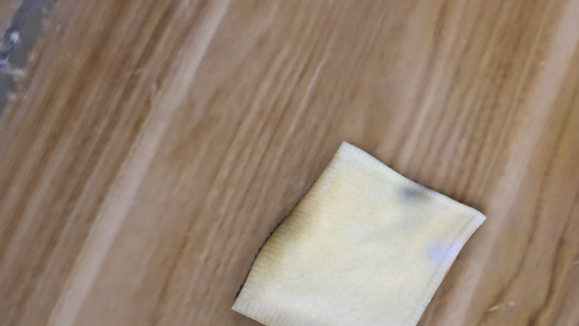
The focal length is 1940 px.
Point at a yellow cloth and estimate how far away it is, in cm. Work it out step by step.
Pixel: (364, 239)
Opposite edges: (287, 216), (426, 306)
Span in pixels = sqrt((426 - 287)^2 + (306 - 216)^2) = 166 px
Physical span: about 8.4 cm
Depth = focal length * physical span / span in pixels = 1940 * 8.4 / 166 = 98.2 cm
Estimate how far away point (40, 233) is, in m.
0.956
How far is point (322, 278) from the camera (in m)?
0.932
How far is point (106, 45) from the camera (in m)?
0.993
